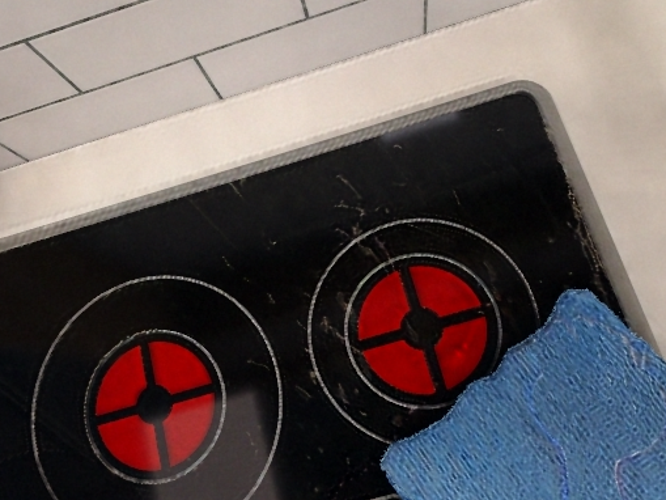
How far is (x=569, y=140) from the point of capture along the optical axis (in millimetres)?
240

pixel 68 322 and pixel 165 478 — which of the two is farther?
pixel 68 322

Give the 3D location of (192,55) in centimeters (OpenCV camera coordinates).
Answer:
(-5.7, -8.0, 23.6)

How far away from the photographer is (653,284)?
0.23m

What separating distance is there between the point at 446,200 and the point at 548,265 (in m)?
0.05

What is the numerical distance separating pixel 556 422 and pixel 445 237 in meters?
0.08

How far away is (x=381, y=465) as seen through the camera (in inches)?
8.37

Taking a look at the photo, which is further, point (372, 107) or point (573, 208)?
point (372, 107)

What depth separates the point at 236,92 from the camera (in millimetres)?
269

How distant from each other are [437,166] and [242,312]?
0.336ft

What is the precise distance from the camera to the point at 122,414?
238mm

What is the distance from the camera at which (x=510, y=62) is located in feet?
0.84

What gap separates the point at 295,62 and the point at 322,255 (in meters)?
0.09

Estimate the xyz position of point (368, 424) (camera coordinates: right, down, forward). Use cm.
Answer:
(1.4, 6.8, 22.3)

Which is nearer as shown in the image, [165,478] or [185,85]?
[165,478]

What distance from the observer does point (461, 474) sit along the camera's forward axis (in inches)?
8.20

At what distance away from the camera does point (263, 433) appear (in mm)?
228

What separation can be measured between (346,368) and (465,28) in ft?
0.53

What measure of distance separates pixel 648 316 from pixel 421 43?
150 millimetres

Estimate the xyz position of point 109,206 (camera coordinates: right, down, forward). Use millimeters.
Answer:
(-102, -20, 262)

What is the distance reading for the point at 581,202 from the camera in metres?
0.23
